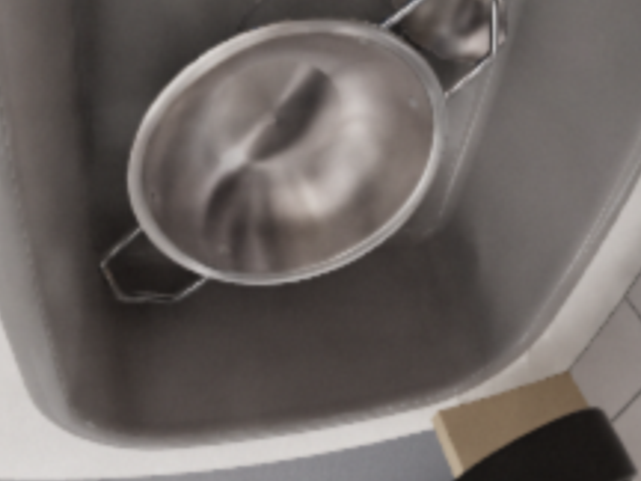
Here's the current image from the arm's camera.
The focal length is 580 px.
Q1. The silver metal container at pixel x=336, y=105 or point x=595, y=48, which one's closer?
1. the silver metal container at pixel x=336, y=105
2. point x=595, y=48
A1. 2.

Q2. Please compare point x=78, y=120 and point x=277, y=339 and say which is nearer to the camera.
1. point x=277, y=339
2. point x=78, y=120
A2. 2.

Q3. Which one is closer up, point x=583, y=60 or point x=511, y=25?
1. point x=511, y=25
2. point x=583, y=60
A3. 2.

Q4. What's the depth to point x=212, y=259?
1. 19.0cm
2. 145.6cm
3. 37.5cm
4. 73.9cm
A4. 1.

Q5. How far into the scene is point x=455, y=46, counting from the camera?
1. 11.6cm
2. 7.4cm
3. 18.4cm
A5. 3.

